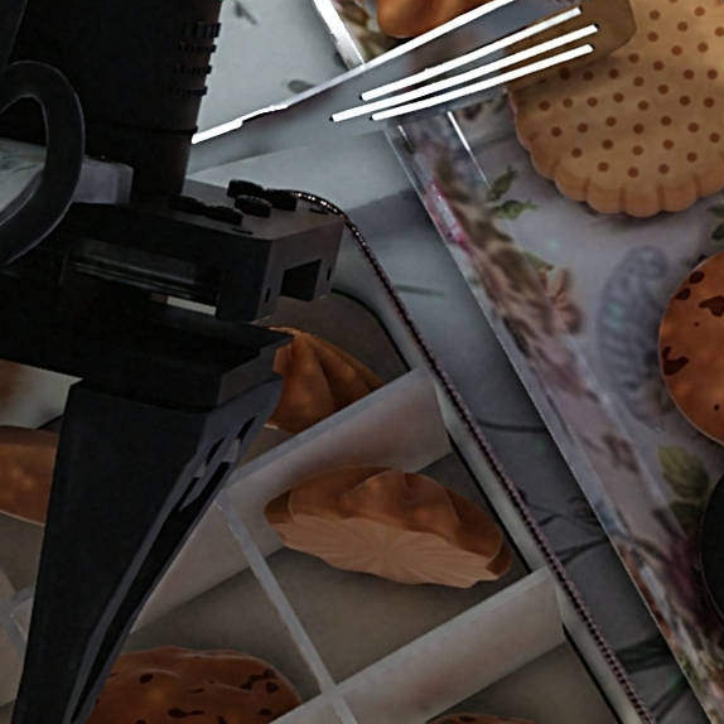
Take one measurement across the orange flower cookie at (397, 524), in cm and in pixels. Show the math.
True span ≈ 4.5 cm
Opposite edges: (276, 496), (510, 551)
Apparent span = sqrt((510 - 276)^2 + (551 - 496)^2) = 240 px
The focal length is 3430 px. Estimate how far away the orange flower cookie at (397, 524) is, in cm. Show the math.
Depth = focal length * true span / apparent span = 3430 * 4.5 / 240 = 64.3 cm
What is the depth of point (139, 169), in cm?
53.9
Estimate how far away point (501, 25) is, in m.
0.656
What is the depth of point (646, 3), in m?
0.691
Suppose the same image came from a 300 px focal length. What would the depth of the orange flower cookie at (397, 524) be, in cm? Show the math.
Depth = focal length * true span / apparent span = 300 * 4.5 / 240 = 5.6 cm
